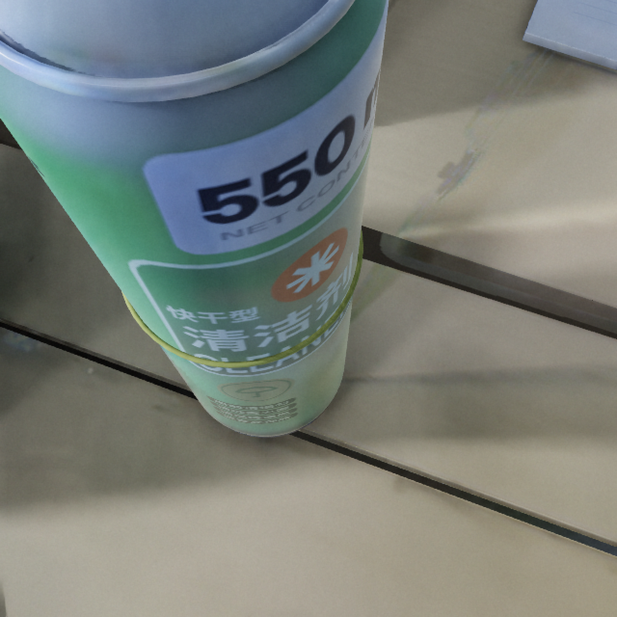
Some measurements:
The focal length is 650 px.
Not the pixel distance, the real one: how far is the surface at (341,19) from the surface at (94,54)?
=> 1.3 in
Order the surface at (341,19) and the surface at (390,383) by distance to the camera: which is closest?
=> the surface at (341,19)
Work out which of the surface at (28,410) and the surface at (577,7) is closer to the camera.
=> the surface at (28,410)
When you look at this photo, can you tell me which of the two, the surface at (94,54) or the surface at (372,555), is positioned farther away from the camera that took it?
=> the surface at (372,555)
